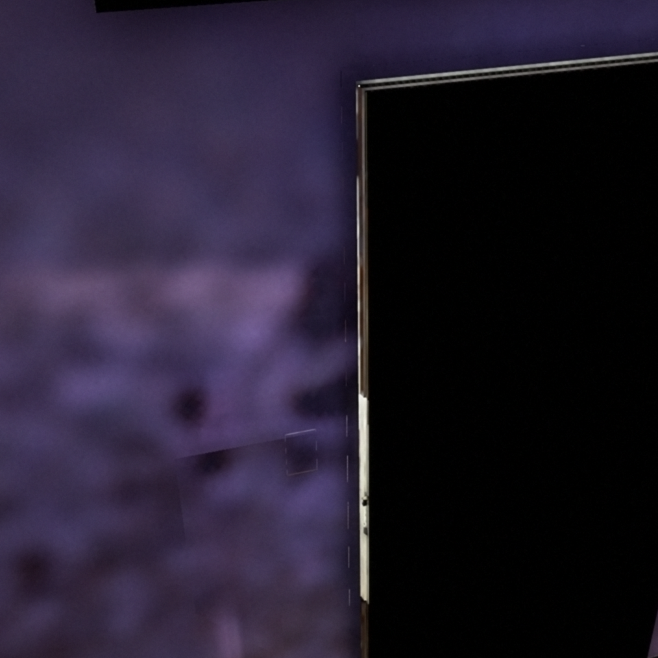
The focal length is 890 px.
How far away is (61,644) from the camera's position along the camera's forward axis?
2.215 metres

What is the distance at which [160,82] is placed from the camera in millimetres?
1641

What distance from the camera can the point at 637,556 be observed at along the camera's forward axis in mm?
2598

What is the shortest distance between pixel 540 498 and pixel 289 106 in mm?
1266

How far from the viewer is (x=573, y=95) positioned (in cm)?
183.3

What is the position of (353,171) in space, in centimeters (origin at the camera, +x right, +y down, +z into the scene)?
(5.1, -32.4, 183.2)

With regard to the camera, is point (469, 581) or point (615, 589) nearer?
point (469, 581)

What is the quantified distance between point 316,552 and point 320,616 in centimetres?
23.3

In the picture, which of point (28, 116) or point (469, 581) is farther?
point (469, 581)

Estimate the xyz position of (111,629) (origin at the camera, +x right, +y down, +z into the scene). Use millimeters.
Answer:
(-548, 756, 2237)

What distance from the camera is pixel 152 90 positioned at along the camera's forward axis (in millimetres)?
1644

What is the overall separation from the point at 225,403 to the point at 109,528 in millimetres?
416

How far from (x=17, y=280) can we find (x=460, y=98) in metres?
0.943

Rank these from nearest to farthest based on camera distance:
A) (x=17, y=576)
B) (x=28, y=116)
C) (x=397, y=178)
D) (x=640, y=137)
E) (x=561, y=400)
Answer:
1. (x=28, y=116)
2. (x=397, y=178)
3. (x=640, y=137)
4. (x=17, y=576)
5. (x=561, y=400)

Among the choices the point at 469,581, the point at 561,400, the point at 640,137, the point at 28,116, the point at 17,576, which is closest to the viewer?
the point at 28,116

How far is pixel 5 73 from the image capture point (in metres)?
1.561

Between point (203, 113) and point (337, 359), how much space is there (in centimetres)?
64.9

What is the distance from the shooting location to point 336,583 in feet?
7.810

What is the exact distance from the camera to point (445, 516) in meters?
2.302

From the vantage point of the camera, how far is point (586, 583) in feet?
8.496

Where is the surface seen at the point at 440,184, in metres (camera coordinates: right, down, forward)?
(0.231, -0.299, 1.844)

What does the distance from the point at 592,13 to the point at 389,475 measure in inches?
44.70

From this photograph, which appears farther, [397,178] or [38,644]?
[38,644]
